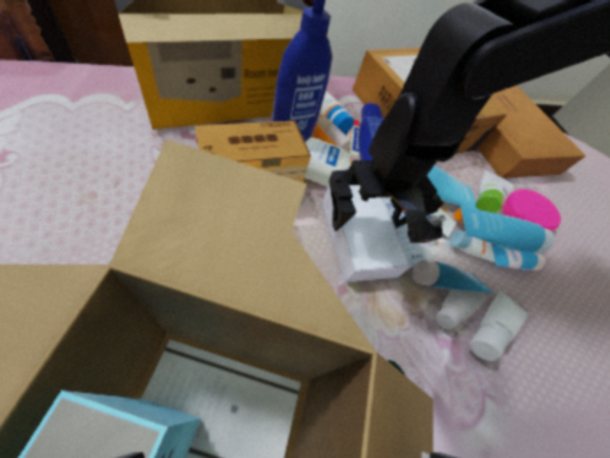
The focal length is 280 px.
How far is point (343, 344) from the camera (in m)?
0.19
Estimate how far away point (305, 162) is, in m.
0.42
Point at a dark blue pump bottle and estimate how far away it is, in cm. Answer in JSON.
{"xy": [302, 88], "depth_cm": 43.3}
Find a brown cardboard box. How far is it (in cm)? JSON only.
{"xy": [512, 146], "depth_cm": 57.7}
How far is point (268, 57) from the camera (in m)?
0.49
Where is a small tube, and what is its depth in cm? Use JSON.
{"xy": [513, 256], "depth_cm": 48.0}
